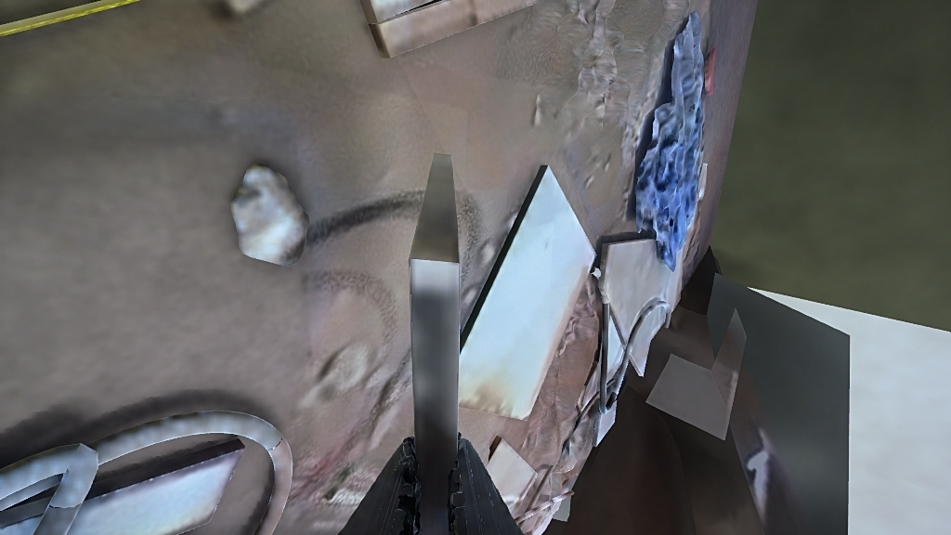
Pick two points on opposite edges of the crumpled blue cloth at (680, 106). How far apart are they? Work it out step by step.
True span ≈ 34.8 cm
Edge pixels: (657, 246), (696, 12)
Span in the image = √((696 − 657)² + (246 − 12)²) = 237 px
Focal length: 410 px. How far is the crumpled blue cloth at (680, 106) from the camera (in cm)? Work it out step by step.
Depth = focal length × true span / span in the image = 410 × 34.8 / 237 = 60.2 cm
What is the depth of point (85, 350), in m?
0.146
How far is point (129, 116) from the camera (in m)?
0.141
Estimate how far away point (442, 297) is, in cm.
6.4
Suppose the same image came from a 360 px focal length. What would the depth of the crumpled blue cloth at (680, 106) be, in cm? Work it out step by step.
Depth = focal length × true span / span in the image = 360 × 34.8 / 237 = 52.9 cm
